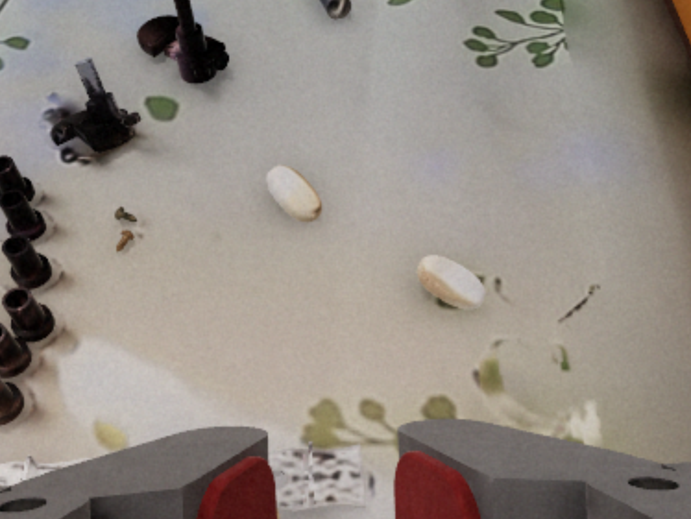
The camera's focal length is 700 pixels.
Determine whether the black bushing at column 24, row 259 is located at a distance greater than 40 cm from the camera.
no
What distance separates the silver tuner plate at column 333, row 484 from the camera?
16.9 cm
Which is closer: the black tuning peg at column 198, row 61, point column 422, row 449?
point column 422, row 449
